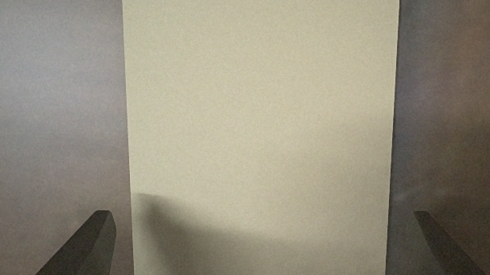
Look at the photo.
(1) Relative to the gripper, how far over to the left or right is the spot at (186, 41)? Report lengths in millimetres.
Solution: Around 23 mm to the left.
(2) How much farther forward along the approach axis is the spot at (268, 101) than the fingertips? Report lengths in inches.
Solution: It's 1.1 in.
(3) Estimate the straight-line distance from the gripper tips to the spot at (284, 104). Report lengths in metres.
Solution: That's about 0.036 m.
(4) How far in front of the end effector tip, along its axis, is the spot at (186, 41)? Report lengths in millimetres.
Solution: 36 mm from the fingertips.
